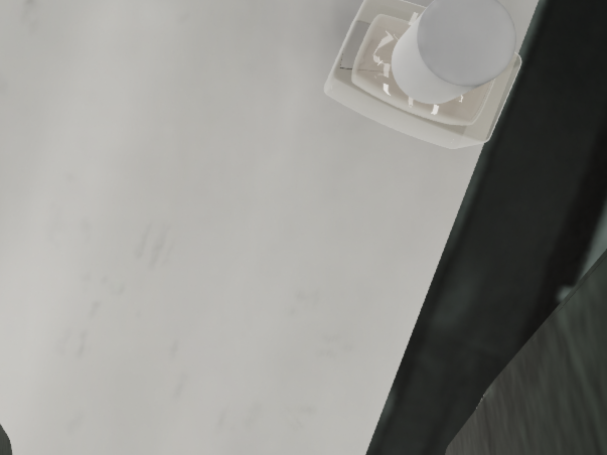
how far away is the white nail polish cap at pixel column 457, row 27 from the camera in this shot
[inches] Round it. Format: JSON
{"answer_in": 6}
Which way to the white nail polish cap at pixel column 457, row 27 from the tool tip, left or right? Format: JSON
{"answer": "right"}
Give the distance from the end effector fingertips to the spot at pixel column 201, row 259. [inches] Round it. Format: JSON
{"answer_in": 5}
